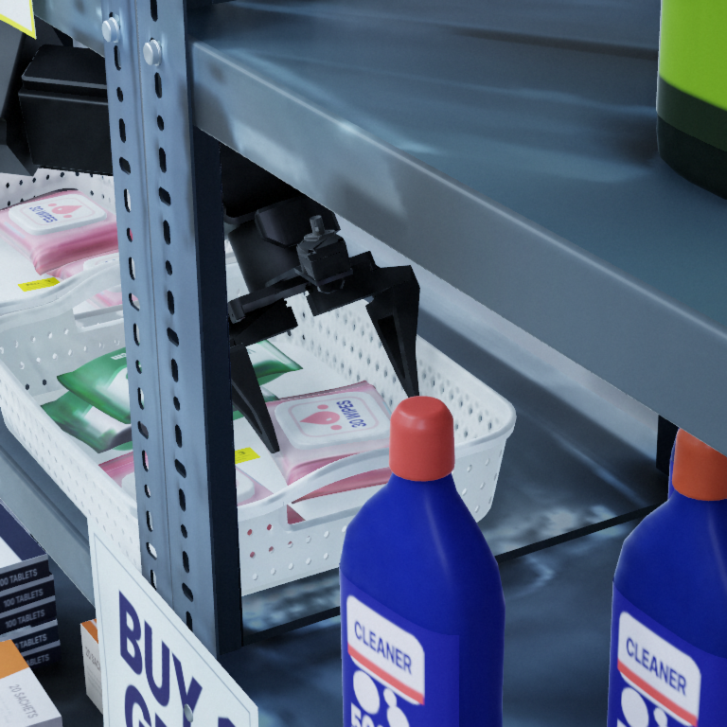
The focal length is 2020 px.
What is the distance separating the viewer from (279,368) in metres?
1.41

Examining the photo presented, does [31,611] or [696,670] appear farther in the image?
[31,611]

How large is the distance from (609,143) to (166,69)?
0.26m

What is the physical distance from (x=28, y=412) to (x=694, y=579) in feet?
1.78

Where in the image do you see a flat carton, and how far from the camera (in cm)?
(30, 594), 181.5 cm

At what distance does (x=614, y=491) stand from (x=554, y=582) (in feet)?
0.40

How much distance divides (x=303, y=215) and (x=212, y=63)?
39.6 cm

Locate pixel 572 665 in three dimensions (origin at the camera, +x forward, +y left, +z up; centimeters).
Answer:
(114.0, -11.8, -17.0)

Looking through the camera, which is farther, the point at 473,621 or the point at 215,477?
the point at 215,477

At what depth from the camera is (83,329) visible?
1.46 metres

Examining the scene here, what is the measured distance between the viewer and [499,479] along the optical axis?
1.34 metres

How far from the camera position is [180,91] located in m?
0.96

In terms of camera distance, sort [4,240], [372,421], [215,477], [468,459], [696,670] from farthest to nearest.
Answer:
[4,240]
[372,421]
[468,459]
[215,477]
[696,670]

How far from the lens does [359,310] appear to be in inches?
56.61

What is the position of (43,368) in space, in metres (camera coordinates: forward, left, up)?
(1.445, 0.229, -0.004)

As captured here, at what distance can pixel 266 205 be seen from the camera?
134.0 cm

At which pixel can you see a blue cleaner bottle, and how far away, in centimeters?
(413, 645), 97.2 centimeters

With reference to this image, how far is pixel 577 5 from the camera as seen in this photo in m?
0.99

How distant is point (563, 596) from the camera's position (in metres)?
1.21
